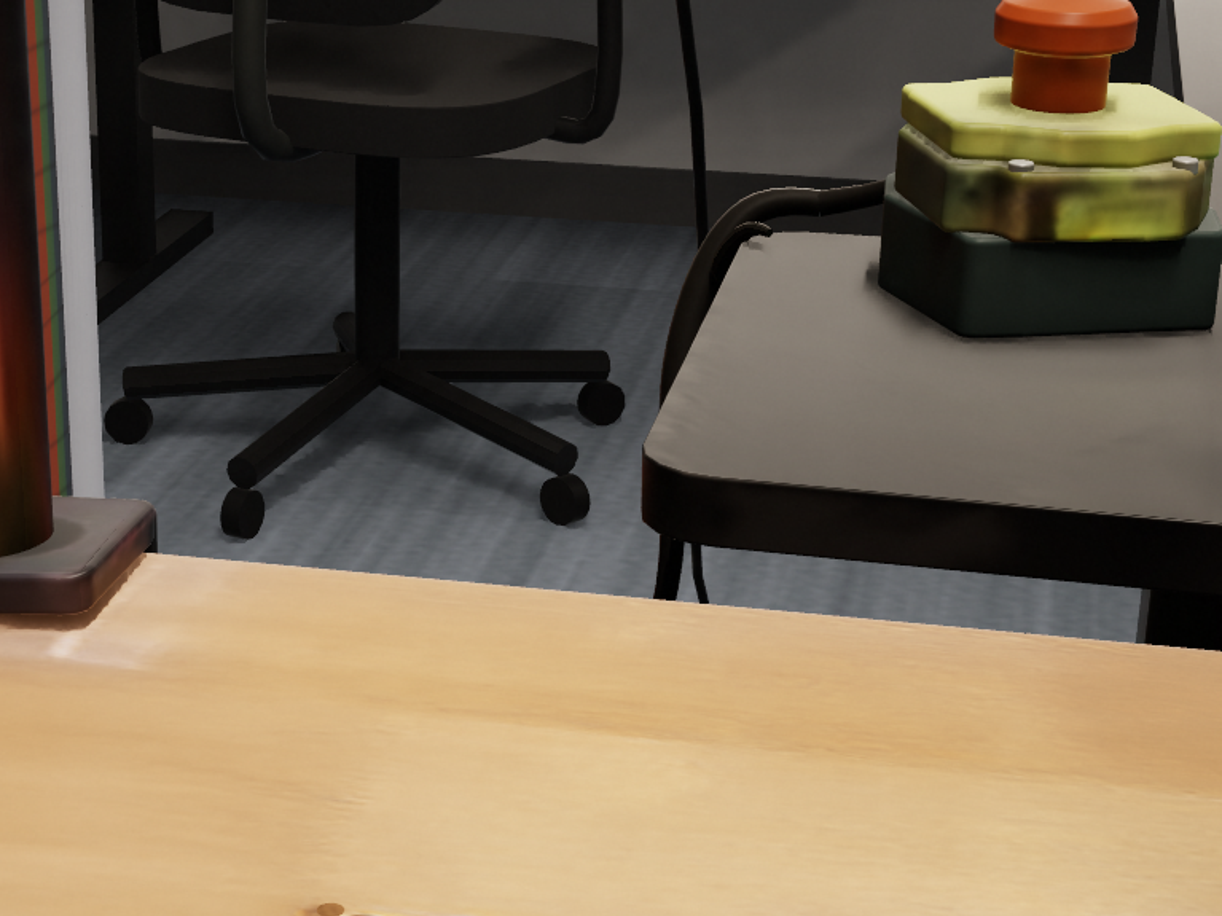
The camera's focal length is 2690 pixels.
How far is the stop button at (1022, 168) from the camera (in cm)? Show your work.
Real size ≈ 9.1 cm
Edges: (895, 168), (1212, 168)
Apparent size = 1212 - 895 = 317 px
Distance from the camera = focal length × real size / apparent size = 2690 × 9.1 / 317 = 77.2 cm
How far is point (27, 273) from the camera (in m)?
0.525
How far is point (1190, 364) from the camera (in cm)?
74.9
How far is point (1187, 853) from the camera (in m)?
0.443
